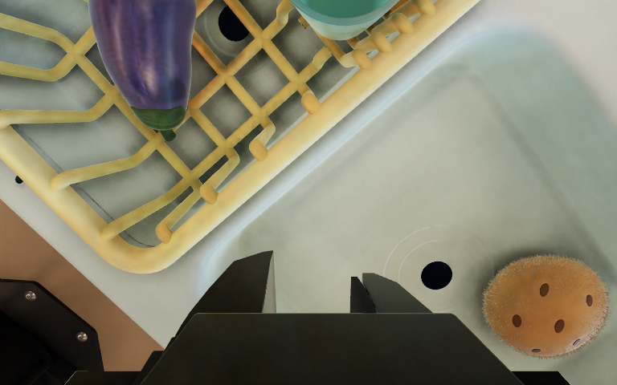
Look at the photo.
closer one (the purple eggplant at (161, 91), the orange-brown cookie at (520, 308)) ... the purple eggplant
the surface at (481, 273) depth from viewpoint ... 19.6 cm
distance from the yellow dish rack at (27, 162) to the orange-brown cookie at (520, 308) ... 22.3 cm
Euclidean the purple eggplant at (161, 91)–the surface at (204, 241) ... 6.4 cm
the yellow dish rack at (27, 162) distance from lens ... 12.4 cm
the surface at (108, 50) camera range ... 12.8 cm
